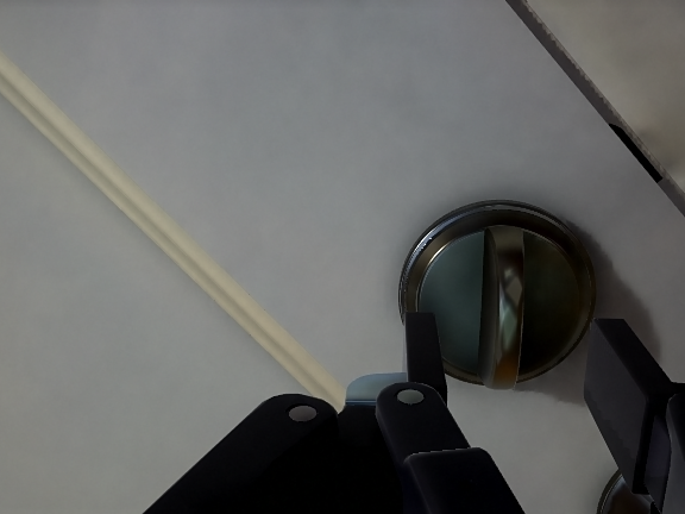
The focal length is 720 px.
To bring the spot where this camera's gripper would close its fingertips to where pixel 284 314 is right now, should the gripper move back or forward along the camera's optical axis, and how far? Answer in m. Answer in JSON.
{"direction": "forward", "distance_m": 0.074}

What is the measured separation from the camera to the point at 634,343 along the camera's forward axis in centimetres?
15.0

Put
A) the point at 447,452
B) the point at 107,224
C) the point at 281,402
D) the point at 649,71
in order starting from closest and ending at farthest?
the point at 447,452 < the point at 281,402 < the point at 649,71 < the point at 107,224

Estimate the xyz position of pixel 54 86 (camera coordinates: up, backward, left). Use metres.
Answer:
(0.053, -0.225, 0.090)

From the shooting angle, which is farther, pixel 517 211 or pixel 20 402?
pixel 20 402

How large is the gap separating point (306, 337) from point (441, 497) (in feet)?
0.510

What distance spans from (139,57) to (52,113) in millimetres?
35

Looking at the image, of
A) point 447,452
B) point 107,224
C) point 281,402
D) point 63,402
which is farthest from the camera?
point 63,402

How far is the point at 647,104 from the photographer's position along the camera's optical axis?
0.208 meters

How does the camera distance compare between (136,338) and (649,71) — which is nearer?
(649,71)

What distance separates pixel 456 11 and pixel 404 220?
6.5 centimetres

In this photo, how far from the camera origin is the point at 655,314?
23.2 centimetres

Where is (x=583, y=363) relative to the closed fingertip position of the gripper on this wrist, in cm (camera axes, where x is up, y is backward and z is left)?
(-1.3, -7.1, -4.1)

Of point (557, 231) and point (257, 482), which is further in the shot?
point (557, 231)

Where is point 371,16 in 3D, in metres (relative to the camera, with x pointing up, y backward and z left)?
(0.071, -0.211, -0.009)

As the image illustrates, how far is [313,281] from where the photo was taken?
238 millimetres

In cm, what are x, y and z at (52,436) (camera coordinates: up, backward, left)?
(-6.9, -27.8, 11.1)

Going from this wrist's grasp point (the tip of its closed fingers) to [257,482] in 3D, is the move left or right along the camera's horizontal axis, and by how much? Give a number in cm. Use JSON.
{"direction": "left", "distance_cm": 5.2}

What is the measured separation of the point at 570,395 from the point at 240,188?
0.131 metres

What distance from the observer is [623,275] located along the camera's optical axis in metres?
0.229

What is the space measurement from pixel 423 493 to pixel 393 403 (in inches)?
1.11

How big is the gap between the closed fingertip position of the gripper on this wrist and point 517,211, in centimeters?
6.3

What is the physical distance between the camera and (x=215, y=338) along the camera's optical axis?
26.0cm

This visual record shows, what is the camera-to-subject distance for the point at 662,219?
0.730ft

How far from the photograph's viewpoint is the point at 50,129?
0.237m

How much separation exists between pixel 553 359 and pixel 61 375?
17.8 centimetres

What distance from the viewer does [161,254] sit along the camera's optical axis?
25.1 cm
